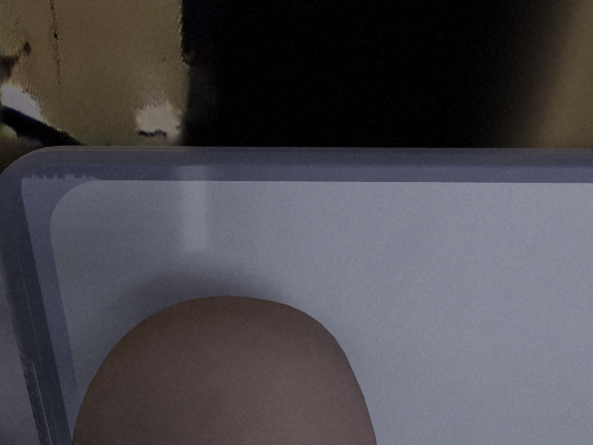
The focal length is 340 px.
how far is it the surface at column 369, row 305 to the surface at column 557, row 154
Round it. ~11cm
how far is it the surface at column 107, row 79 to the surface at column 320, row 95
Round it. ~51cm
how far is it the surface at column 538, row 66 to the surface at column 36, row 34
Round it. ~117cm
